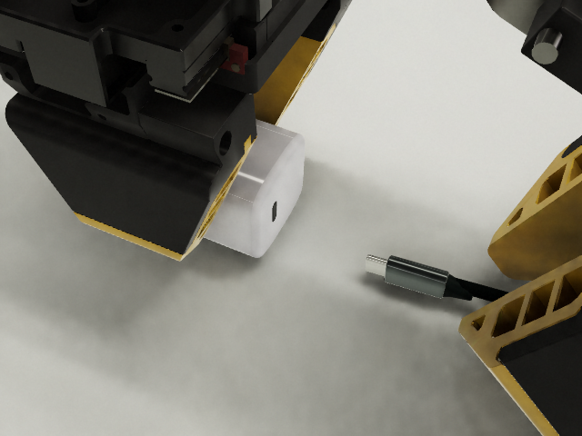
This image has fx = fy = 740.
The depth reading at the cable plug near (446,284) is 22.6 cm.
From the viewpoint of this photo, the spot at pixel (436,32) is 32.3 cm away.
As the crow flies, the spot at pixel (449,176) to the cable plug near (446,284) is 5.6 cm.
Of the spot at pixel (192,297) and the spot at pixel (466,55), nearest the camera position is the spot at pixel (192,297).
